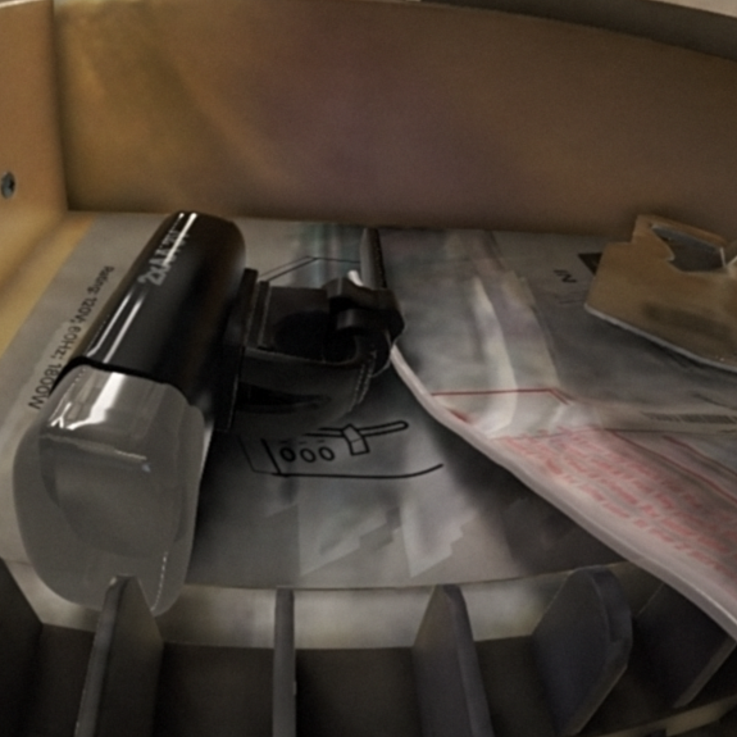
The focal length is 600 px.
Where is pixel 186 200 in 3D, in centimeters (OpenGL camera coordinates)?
(-6.6, 5.9, -20.2)

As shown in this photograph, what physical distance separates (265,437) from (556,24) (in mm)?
163

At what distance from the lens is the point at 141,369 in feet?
0.248

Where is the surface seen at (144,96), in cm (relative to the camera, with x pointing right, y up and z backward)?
(-7.6, 8.9, -17.7)

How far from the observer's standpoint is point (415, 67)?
0.586 ft

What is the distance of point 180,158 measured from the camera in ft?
0.629

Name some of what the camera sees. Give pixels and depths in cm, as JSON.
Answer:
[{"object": "metal bracket", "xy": [728, 335], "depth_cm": 14.4}]

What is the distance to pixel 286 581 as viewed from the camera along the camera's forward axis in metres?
0.095

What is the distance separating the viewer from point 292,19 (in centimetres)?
16.6

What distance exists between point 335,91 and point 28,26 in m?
0.103

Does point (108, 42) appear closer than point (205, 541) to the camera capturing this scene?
No

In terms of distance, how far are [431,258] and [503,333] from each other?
0.163 feet

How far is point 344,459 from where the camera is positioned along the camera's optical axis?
11.9cm

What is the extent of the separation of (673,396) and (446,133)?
120 mm

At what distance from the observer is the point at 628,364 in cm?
14.2

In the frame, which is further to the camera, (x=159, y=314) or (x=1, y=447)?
(x=1, y=447)

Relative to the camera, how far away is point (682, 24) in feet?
0.631

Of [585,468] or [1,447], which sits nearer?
[585,468]
